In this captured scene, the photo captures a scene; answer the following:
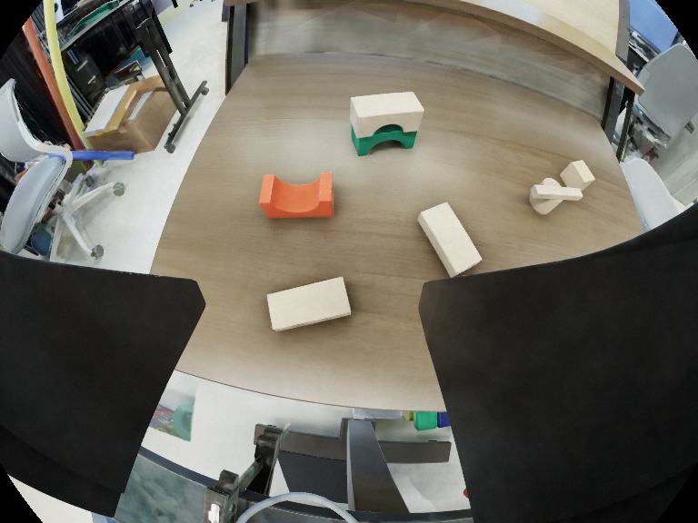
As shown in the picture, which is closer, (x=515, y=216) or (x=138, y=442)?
(x=138, y=442)

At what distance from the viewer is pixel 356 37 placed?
0.33 m

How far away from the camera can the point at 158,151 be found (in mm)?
1174

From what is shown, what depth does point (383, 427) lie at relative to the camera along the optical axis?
2.563 ft

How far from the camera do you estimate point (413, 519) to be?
0.14 m

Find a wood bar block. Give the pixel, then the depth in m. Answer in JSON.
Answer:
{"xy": [548, 193], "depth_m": 0.210}

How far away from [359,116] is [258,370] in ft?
0.73

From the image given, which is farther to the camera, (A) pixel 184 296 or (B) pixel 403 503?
(B) pixel 403 503

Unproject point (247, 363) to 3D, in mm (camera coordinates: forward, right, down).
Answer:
(201, -81, 81)

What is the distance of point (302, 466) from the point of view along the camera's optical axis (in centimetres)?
65.5

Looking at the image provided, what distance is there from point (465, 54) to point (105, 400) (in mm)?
508

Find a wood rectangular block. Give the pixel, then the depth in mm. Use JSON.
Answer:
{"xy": [284, 311], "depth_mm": 200}

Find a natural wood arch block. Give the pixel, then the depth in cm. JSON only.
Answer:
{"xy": [374, 117], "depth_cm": 21.4}

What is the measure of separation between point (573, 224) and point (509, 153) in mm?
113

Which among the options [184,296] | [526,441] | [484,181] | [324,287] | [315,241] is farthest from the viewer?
[484,181]

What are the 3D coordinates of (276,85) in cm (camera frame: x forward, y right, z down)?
(31.3, -9.7, -23.7)

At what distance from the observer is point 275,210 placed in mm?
228

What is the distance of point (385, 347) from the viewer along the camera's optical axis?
0.21 m

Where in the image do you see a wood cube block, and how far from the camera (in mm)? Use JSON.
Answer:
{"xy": [579, 170], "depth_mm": 237}

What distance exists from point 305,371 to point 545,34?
1.506 feet

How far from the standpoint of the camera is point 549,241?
237 millimetres
